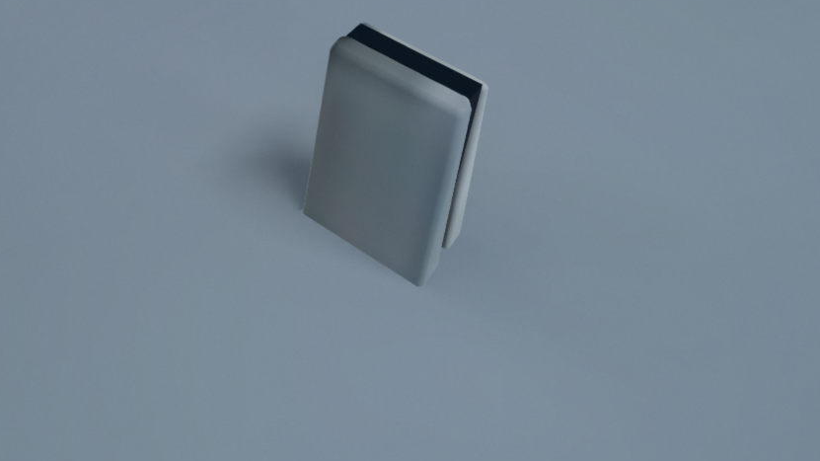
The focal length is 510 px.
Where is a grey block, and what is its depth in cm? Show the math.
Location: (417, 197)
Endpoints: (314, 139), (472, 170)
Size in pixels = √((472 − 314)² + (170 − 139)²) = 161 px
Physical size ≈ 4.0 cm
Distance = focal length × physical size / size in pixels = 510 × 4.0 / 161 = 12.7 cm
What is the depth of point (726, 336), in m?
0.144
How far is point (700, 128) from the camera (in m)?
0.185
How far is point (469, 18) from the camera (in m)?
0.209
